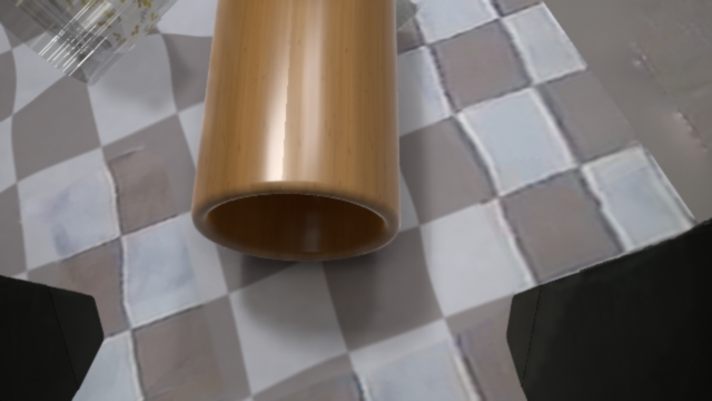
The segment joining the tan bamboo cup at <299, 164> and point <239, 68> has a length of forty-three millimetres.
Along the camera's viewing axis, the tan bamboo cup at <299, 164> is one hundred seventy-six millimetres out.
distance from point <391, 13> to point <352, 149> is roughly seventy millimetres
